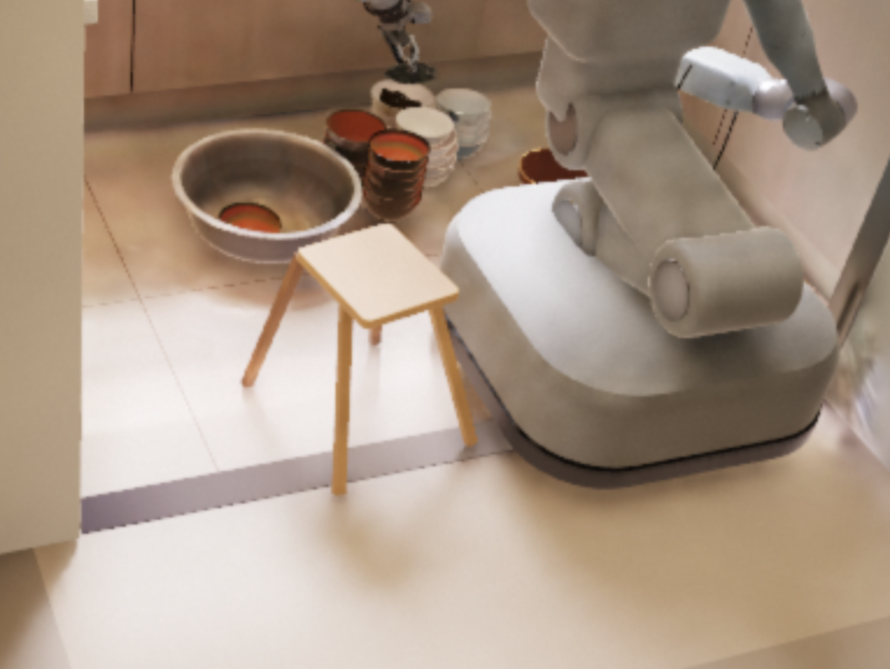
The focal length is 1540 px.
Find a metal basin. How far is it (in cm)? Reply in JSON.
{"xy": [273, 157], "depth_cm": 313.5}
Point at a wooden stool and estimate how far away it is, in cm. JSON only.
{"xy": [383, 273], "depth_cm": 247.0}
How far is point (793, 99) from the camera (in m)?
2.73
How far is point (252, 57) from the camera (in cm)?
323.2
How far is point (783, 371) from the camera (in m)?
2.49
